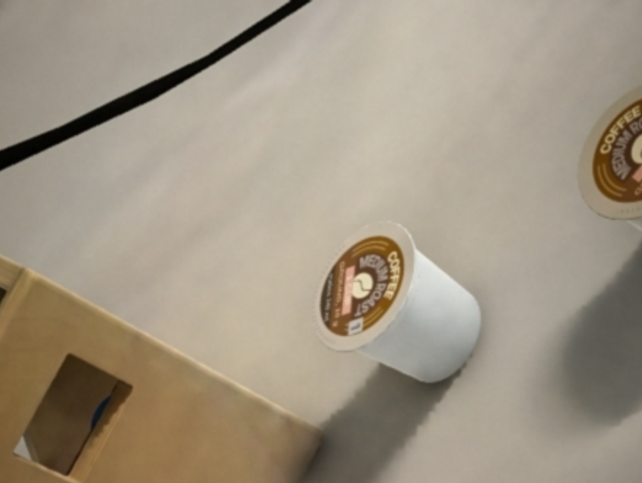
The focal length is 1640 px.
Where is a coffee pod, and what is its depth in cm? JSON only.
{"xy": [381, 322], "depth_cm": 56.0}
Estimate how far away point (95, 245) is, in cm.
78.2
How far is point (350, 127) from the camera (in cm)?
69.2
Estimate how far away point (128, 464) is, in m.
0.569
